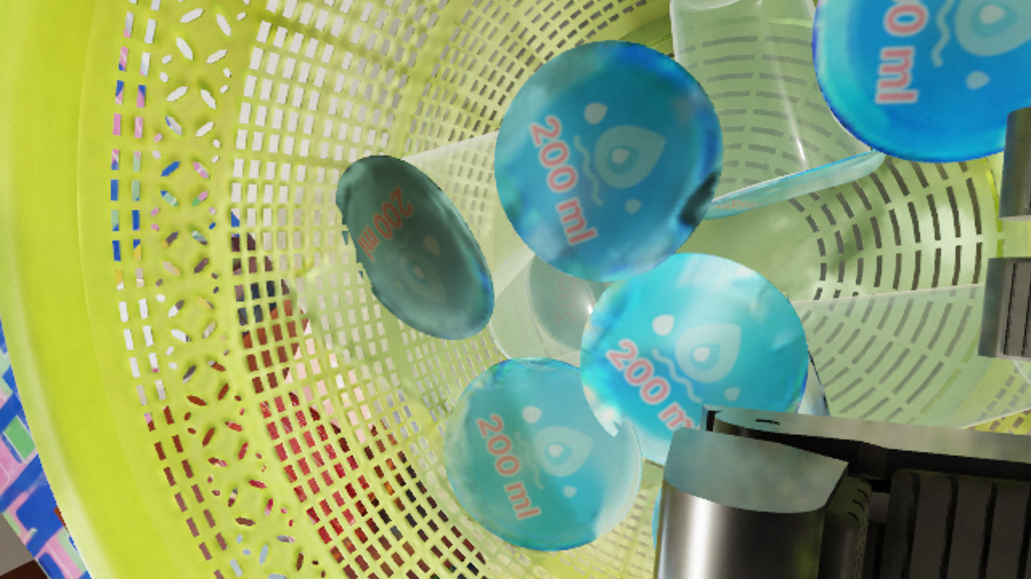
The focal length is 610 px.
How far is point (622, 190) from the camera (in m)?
0.19
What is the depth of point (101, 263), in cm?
16.4
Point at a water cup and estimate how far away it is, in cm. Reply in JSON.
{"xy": [681, 355], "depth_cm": 19.3}
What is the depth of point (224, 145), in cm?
18.3
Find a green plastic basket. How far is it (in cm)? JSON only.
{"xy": [47, 138], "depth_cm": 14.5}
